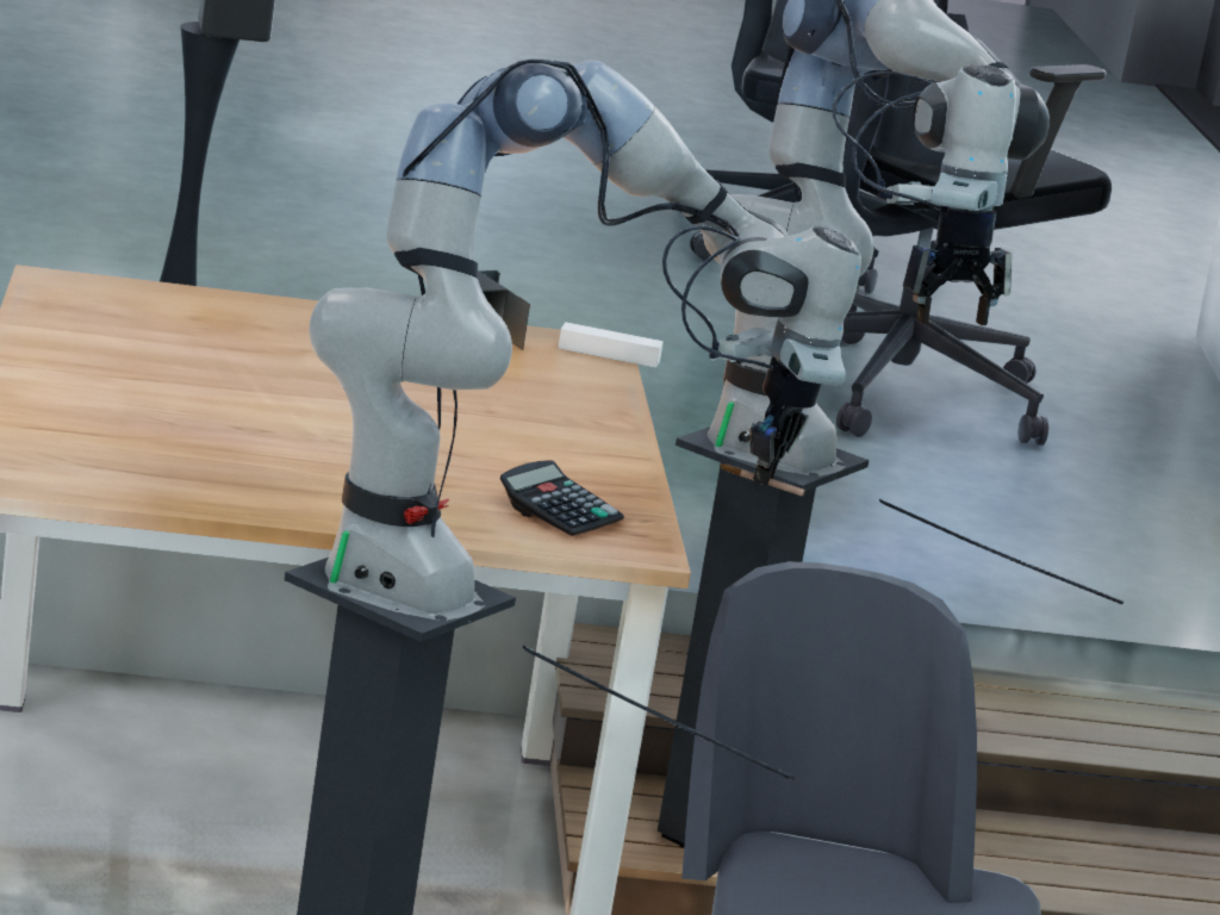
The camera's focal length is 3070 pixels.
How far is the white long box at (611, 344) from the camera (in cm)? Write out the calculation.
True span ~ 16.8 cm
Edge pixels: (560, 335), (661, 354)
Span in the image = sqrt((661 - 560)**2 + (354 - 335)**2) = 103 px
Depth = focal length * true span / span in the image = 3070 * 16.8 / 103 = 500.7 cm
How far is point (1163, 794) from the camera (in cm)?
517.7
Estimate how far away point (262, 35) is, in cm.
565.2
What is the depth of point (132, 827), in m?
4.870
